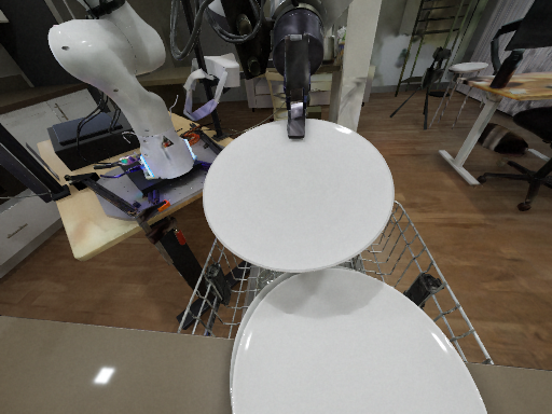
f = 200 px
Q: the depth at the white plate near [254, 202]?
A: Approximately 219 millimeters.
Q: Of the dishwasher rack near [426, 288] and the white looped band near [230, 78], which sits deeper in the scene?
A: The white looped band sits farther back.
Q: Give an estimate of the distance between the dishwasher rack near [426, 288] and the white plate near [254, 202].
A: Roughly 440 millimeters in a straight line.
Q: From the white looped band near [230, 78], how far is the spot at [26, 355]?
A: About 930 millimeters, straight-line.
Q: I'm trying to tell which is farther from the camera, the spot at [26, 355] or the spot at [31, 406].
A: The spot at [26, 355].
Q: Guess how far the spot at [271, 402] is from the lens.
A: The camera is 172 millimeters from the spot at [271, 402].
Q: The spot at [416, 313]: more than 500 millimeters from the lens or not? (yes/no)
A: no
